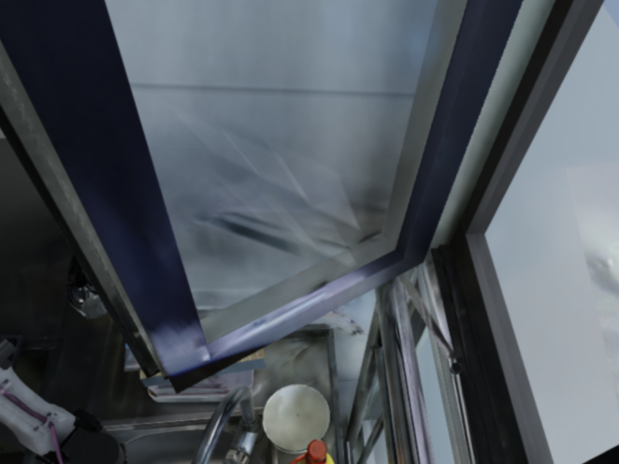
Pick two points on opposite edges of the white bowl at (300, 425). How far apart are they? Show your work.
Physical span ≈ 12.2 cm
Edges: (268, 438), (323, 396)
Span in pixels = √((323 - 268)² + (438 - 396)²) = 69 px
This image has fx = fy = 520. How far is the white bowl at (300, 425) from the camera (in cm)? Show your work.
Depth = focal length × physical span / span in pixels = 520 × 12.2 / 69 = 91.9 cm
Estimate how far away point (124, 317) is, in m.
0.537
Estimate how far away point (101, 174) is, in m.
0.329
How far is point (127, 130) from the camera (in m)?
0.317
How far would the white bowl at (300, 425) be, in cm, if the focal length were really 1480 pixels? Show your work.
Depth = focal length × physical span / span in pixels = 1480 × 12.2 / 69 = 261.7 cm
